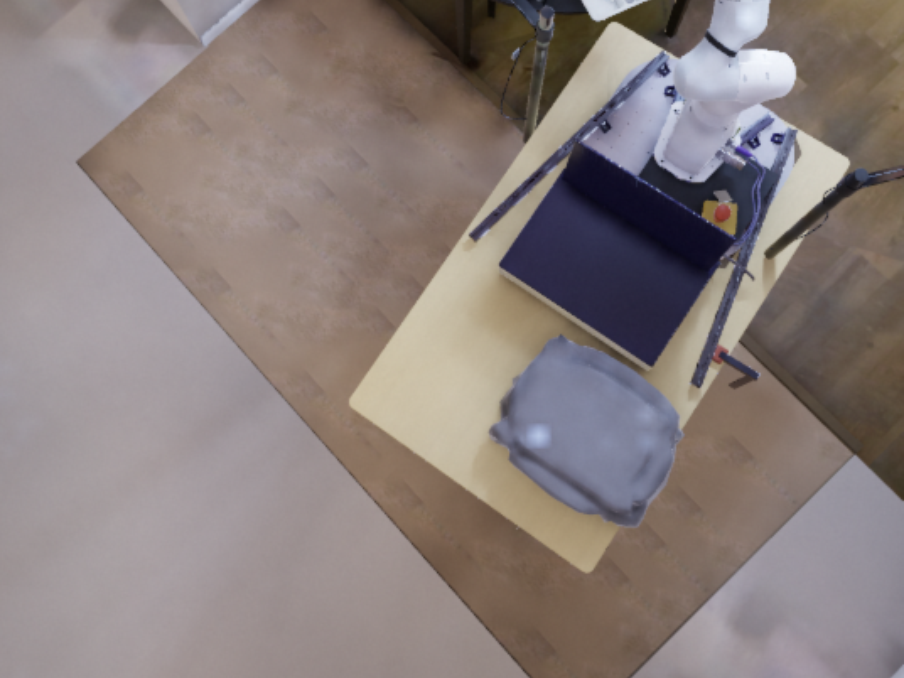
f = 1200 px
the dark navy box located at (646, 250) width (real) (metres) = 0.42
distance camera to the dark navy box located at (646, 250) (metres) = 2.79
